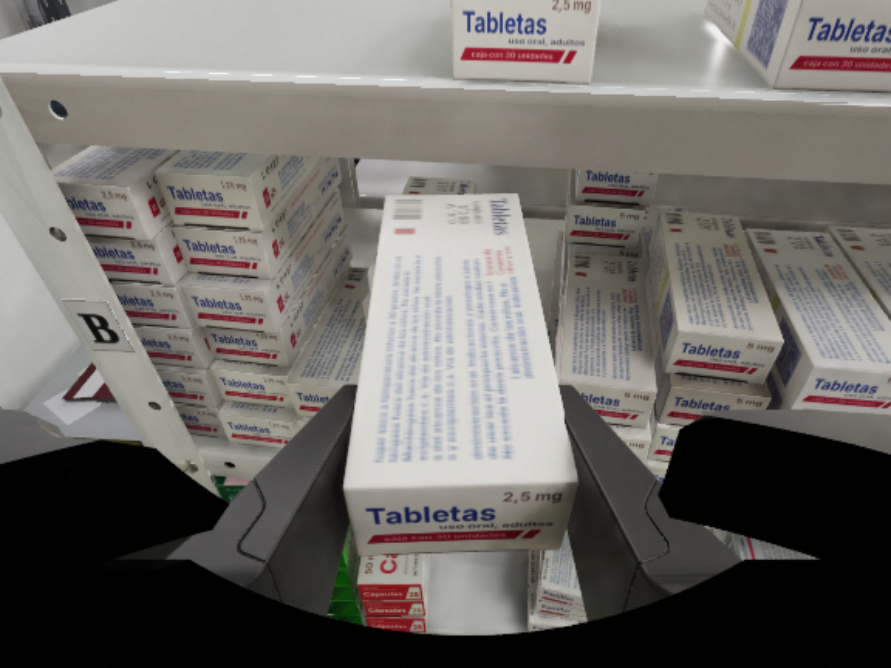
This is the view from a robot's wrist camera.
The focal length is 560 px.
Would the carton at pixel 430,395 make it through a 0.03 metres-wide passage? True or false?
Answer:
False
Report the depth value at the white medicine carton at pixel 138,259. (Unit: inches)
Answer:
Roughly 10.0 inches
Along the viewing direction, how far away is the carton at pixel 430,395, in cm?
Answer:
Roughly 11.7 centimetres
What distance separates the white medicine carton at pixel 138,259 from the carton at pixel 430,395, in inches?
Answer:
Roughly 8.0 inches
